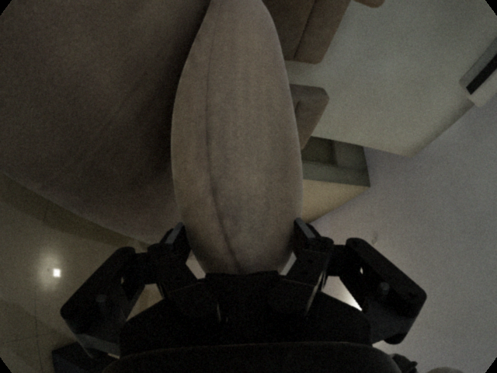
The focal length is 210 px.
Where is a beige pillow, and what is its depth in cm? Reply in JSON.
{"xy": [250, 187], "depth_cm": 11.4}
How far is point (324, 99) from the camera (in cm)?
98.1
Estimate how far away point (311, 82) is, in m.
1.405
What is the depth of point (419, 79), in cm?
110.8
